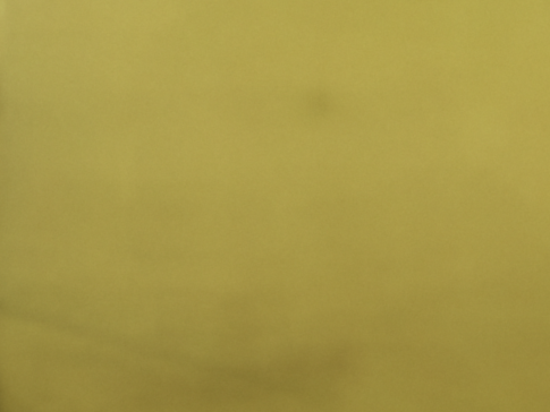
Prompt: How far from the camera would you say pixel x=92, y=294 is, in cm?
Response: 8.7 centimetres

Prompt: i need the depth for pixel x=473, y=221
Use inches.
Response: 3.4 inches

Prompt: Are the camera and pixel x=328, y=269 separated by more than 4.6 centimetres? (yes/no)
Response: yes

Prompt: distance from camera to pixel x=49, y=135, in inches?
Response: 3.5 inches

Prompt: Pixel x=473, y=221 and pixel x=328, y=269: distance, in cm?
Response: 1.3 centimetres

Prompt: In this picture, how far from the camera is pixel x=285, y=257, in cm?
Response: 8.7 centimetres

